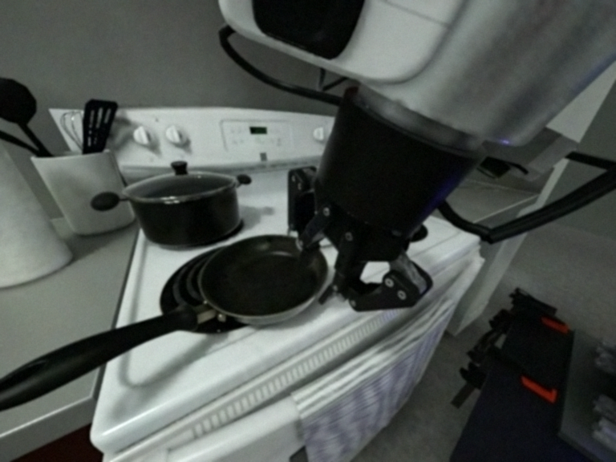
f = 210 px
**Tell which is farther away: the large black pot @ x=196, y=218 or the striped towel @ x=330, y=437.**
The large black pot.

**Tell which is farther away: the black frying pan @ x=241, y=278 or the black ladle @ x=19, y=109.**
The black ladle.

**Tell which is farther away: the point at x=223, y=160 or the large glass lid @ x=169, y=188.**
The point at x=223, y=160.

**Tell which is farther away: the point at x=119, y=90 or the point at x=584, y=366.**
The point at x=119, y=90.

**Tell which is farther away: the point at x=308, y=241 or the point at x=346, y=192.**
The point at x=308, y=241.

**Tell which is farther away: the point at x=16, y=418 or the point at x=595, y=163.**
The point at x=595, y=163.

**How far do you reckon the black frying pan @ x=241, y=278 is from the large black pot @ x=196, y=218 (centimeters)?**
17.5 centimeters.

